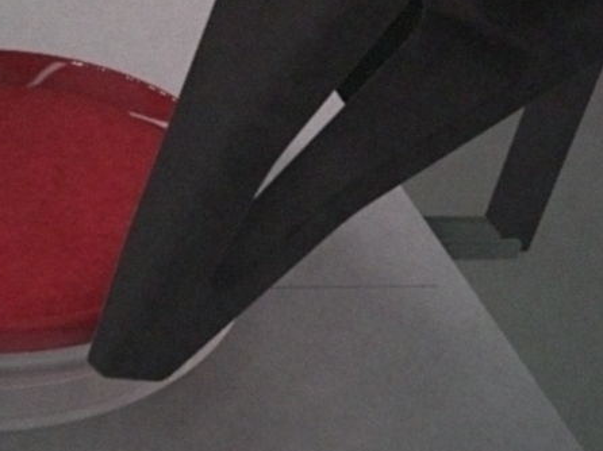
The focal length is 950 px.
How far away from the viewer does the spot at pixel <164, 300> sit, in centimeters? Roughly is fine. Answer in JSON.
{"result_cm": 10}
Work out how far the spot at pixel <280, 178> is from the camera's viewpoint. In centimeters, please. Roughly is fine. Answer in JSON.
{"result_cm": 12}
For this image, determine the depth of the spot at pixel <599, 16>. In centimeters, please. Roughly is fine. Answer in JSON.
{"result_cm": 12}
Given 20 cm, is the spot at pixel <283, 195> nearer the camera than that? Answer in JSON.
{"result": true}
